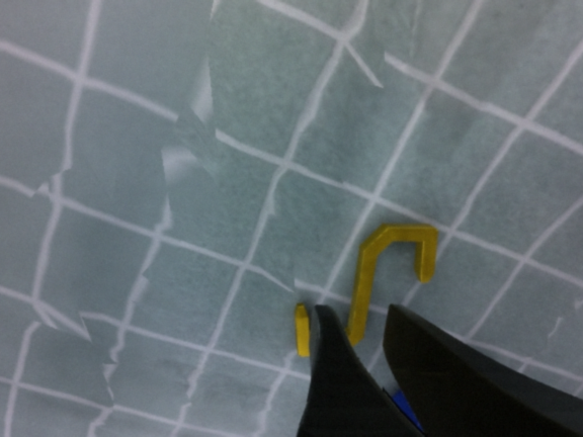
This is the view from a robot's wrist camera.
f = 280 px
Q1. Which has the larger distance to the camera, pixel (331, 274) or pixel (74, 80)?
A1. Pixel (331, 274)

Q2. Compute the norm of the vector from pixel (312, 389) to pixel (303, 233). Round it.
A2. 7 cm

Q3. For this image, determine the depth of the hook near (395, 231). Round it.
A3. 12 cm

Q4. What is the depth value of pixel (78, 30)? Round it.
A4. 9 cm

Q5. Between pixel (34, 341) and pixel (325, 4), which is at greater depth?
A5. Pixel (34, 341)

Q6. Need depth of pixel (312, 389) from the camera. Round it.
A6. 6 cm

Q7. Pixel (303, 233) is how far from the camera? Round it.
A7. 12 cm

